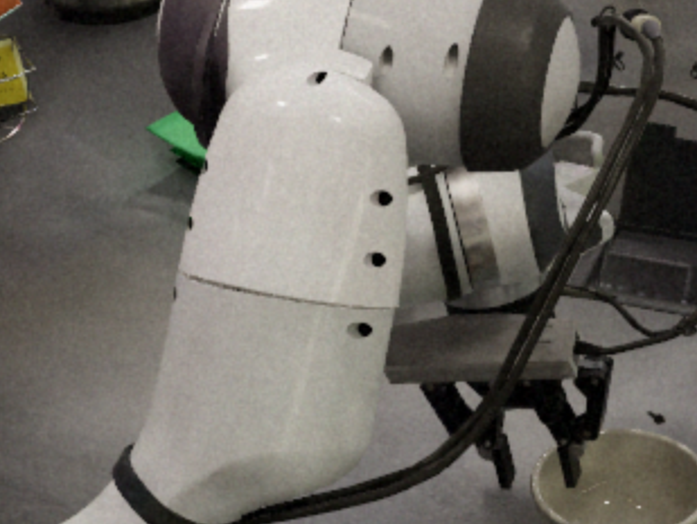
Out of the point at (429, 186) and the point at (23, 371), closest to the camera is the point at (429, 186).
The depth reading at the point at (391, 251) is 1.33 metres.
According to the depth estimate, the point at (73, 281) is 2.35 metres from the camera.
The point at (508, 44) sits 1.37 metres from the camera.
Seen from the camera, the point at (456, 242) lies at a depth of 1.76 metres.
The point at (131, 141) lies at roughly 2.55 metres from the camera.
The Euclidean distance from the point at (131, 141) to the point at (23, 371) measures 0.37 metres.
